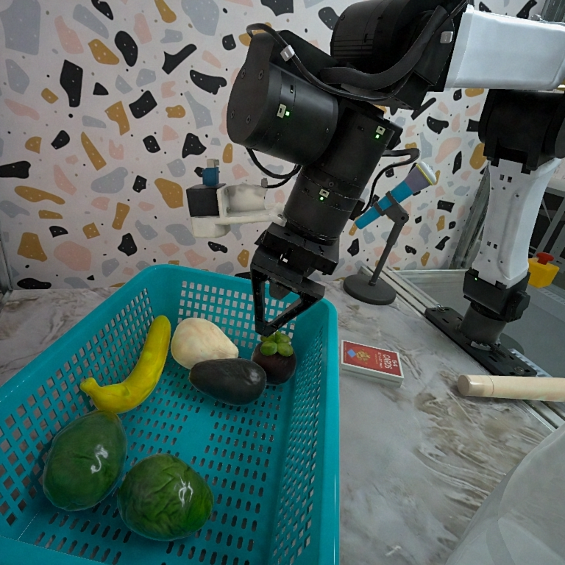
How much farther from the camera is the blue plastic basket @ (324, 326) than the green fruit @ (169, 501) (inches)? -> 6.5
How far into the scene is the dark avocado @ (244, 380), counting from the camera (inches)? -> 15.4
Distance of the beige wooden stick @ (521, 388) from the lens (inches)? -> 19.4
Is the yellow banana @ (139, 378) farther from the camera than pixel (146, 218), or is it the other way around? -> pixel (146, 218)
